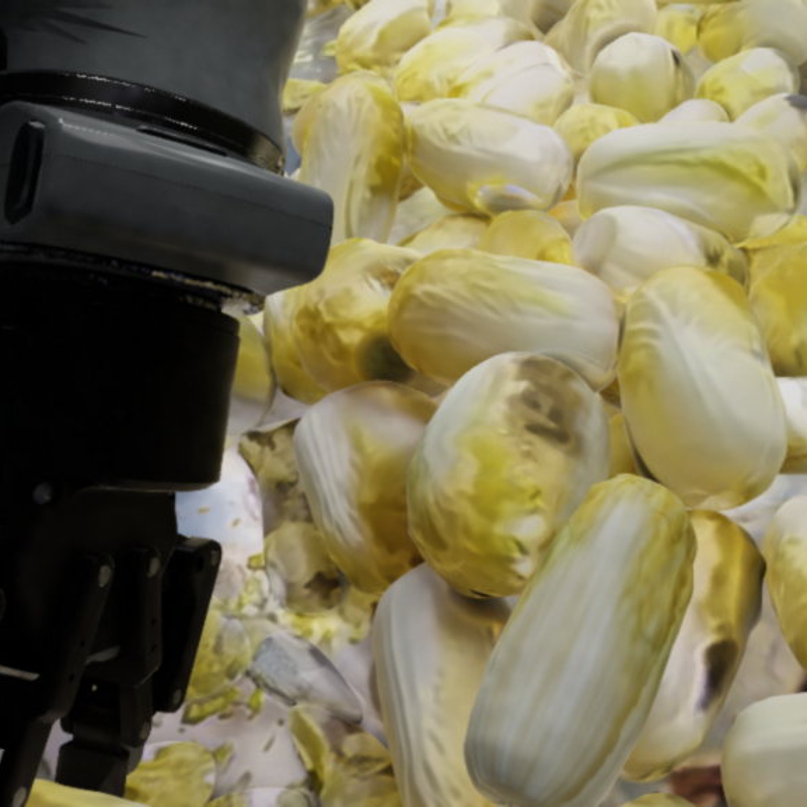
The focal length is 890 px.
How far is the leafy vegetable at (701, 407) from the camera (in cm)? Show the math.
Real span ≈ 13.4 cm
Opposite edges: (661, 270), (731, 508)
Span in pixels = √((731 − 661)² + (508 − 270)²) = 248 px
Depth = focal length × real span / span in pixels = 890 × 13.4 / 248 = 48.1 cm
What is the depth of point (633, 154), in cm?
56.3
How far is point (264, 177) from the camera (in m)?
0.196
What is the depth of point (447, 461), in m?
0.387
